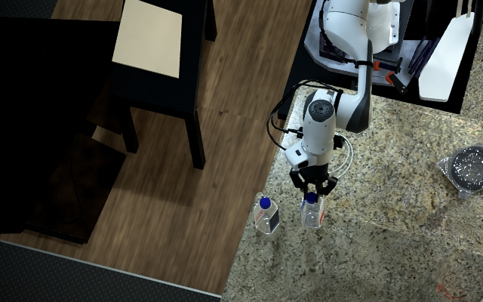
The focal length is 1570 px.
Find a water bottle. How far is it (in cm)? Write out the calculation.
Location: (266, 224)
Edge pixels: (255, 219), (279, 216)
Size in the image = sqrt((279 - 255)^2 + (219 - 216)^2) = 24 px
True size ≈ 7.1 cm
Depth = focal length * true size / size in the image = 1570 * 7.1 / 24 = 464.5 cm
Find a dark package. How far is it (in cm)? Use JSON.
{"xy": [457, 167], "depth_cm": 478.7}
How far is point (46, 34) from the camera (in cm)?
605.6
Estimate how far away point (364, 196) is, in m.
4.798
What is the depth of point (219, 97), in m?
5.903
